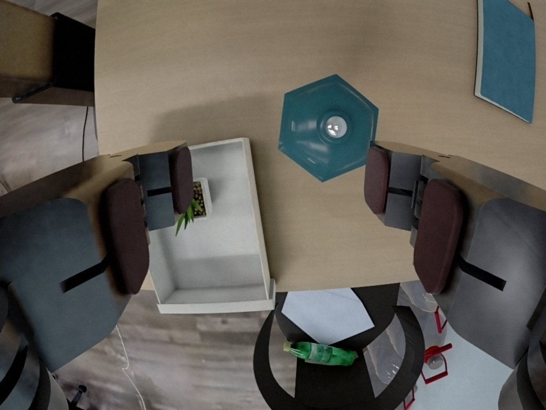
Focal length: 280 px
Is the teal lamp seen at <333, 120> at less than 8 centimeters from the camera?
1: Yes 2: No
-> 2
Tell me the distance between the camera and the blue notebook seen at <504, 28>.
1: 11 centimeters 2: 28 centimeters 3: 18 centimeters
-> 2
depth of the green plastic bottle seen at <332, 354>
1: 87 centimeters 2: 48 centimeters 3: 27 centimeters 4: 156 centimeters
-> 1
How far is pixel <23, 68> from me, looking through this camera?
1: 43 centimeters 2: 25 centimeters
-> 2
How far off is pixel <315, 238> from whoever took this picture?
1: 69 centimeters 2: 40 centimeters
-> 2
What is the direct line distance between pixel <274, 111> and pixel <519, 115>?
1: 18 centimeters 2: 64 centimeters 3: 28 centimeters 4: 42 centimeters
-> 4
Which has the larger depth value, pixel <466, 173> or pixel <519, 115>?
1: pixel <519, 115> 2: pixel <466, 173>
-> 1
What distance separates the teal lamp seen at <333, 120> from the green plastic bottle seen at <332, 354>?
1: 92 centimeters 2: 64 centimeters 3: 44 centimeters 4: 31 centimeters
-> 1
